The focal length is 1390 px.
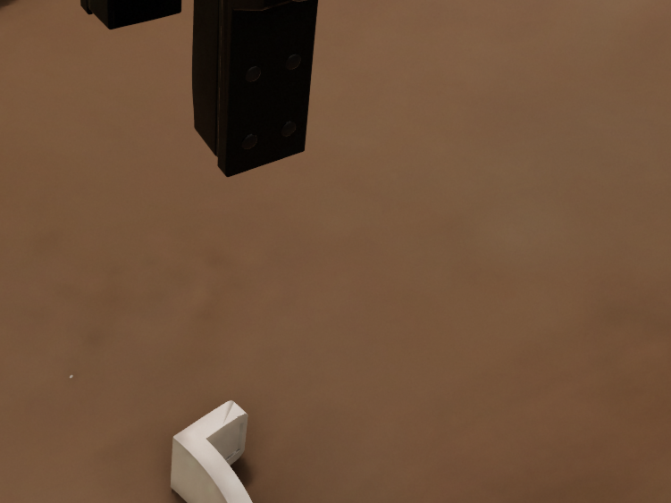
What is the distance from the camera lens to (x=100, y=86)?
1.892 feet

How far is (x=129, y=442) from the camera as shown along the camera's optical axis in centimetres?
44.7

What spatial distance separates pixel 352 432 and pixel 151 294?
91 millimetres

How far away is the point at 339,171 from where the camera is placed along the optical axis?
0.55 meters

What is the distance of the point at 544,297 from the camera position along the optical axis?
0.51m

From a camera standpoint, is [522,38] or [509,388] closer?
[509,388]

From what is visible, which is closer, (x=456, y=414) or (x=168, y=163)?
(x=456, y=414)

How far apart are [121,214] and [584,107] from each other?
0.21m

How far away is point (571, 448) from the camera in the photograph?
0.46 meters

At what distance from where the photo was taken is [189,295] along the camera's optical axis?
1.628 feet

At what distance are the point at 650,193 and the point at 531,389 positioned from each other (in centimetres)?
12.4

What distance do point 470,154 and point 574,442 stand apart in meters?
0.15

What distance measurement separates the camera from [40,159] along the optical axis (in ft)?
1.77

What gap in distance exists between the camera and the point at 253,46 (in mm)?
268

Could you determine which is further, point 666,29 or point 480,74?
point 666,29

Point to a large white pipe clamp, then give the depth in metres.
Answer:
(206, 489), 0.415 metres

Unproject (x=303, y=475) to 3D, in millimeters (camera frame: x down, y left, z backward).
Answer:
(72, 10, -445)

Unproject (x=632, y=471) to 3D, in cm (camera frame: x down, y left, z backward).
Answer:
(7.2, -9.7, -46.0)
